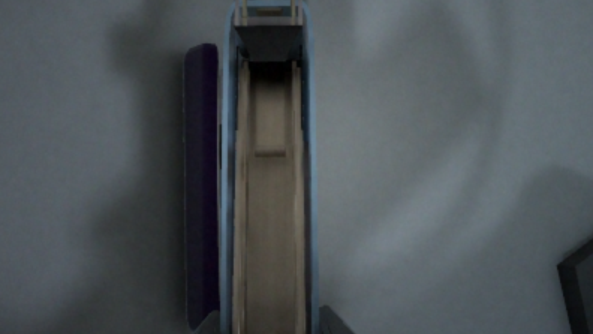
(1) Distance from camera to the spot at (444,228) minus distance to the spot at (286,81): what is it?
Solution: around 6.4 in
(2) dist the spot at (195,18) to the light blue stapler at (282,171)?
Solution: around 4.4 in
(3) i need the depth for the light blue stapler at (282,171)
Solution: around 5.7 in
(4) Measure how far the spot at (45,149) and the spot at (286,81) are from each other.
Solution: around 3.6 in
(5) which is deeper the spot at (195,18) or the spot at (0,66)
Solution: the spot at (195,18)
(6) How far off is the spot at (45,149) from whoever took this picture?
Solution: around 8.1 in
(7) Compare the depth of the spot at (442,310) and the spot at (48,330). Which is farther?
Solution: the spot at (442,310)
